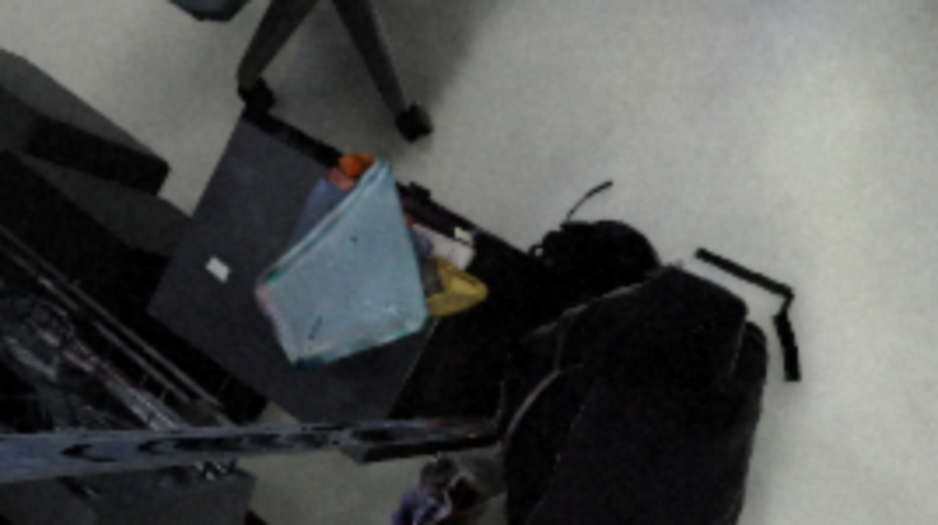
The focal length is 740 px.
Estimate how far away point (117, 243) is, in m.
1.195
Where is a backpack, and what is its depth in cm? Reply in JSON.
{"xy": [589, 477], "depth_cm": 88.4}
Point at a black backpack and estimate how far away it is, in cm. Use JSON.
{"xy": [610, 264], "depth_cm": 101.5}
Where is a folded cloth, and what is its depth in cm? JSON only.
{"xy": [330, 306], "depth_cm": 85.0}
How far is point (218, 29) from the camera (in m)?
1.621
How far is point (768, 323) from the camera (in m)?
1.226
